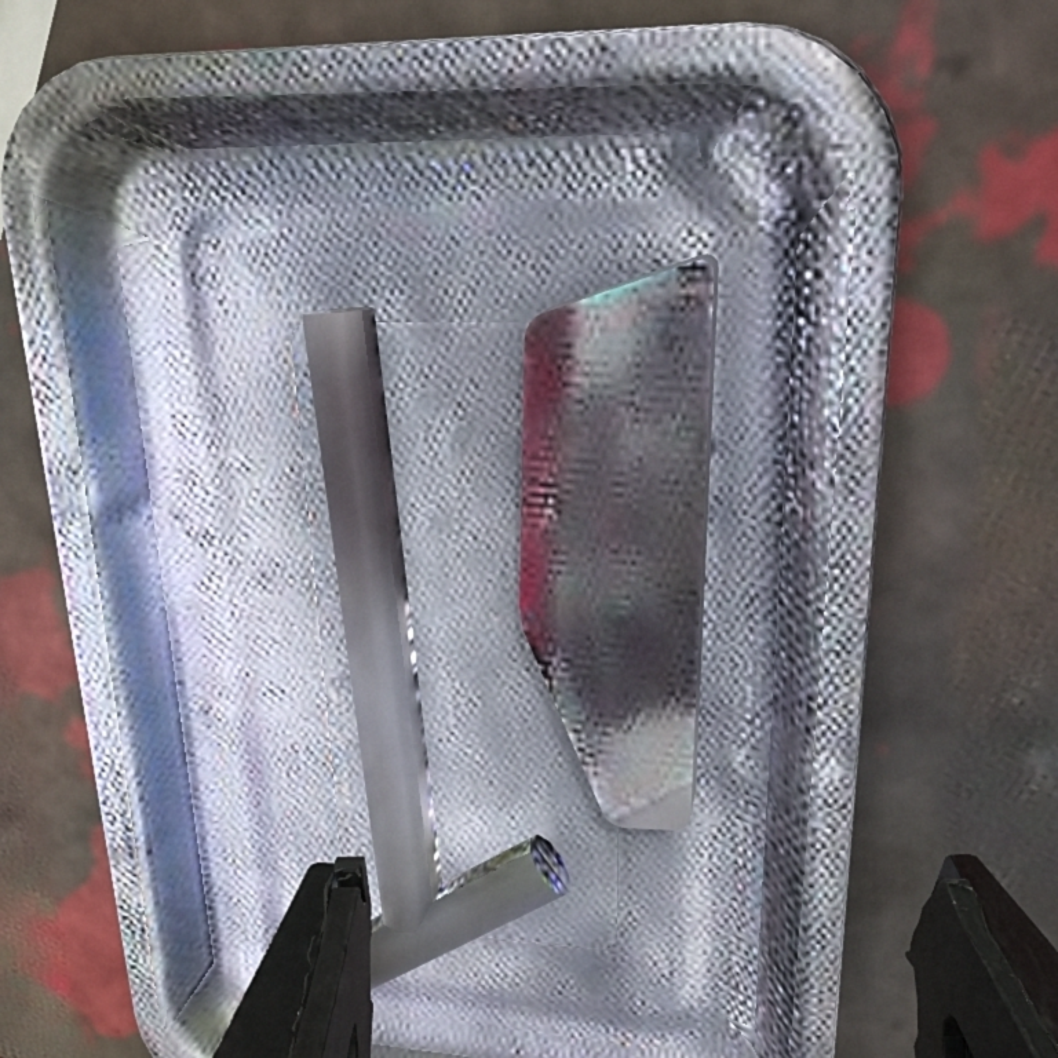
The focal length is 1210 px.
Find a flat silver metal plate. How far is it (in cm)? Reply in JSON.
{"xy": [598, 481], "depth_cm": 27.1}
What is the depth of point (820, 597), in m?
0.267
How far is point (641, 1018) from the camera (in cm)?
33.4
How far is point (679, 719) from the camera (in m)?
0.285
